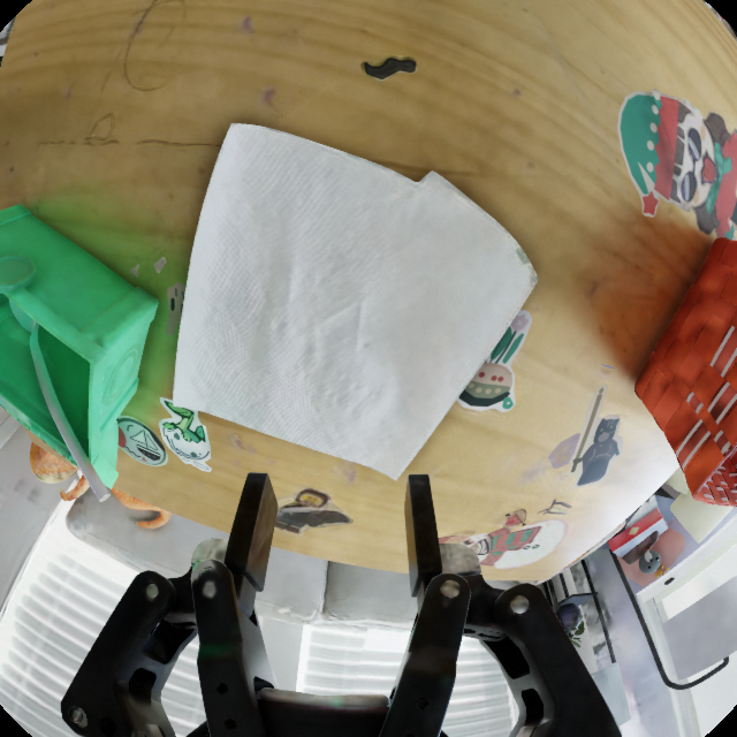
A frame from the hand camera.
Input: Quick one: the white kitchen paper near (293, 249) or the spot at pixel (219, 496), which is farther out from the camera?
Output: The spot at pixel (219, 496)
Input: Quick one: the spot at pixel (438, 328) or the spot at pixel (501, 207), which is farther out from the camera?
Output: The spot at pixel (438, 328)
Input: Quick one: the spot at pixel (138, 502) or the spot at pixel (454, 622), which is farther out from the camera?
Output: The spot at pixel (138, 502)
Input: Quick one: the spot at pixel (628, 513) or the spot at pixel (591, 329), which is farther out from the camera?
Output: The spot at pixel (628, 513)
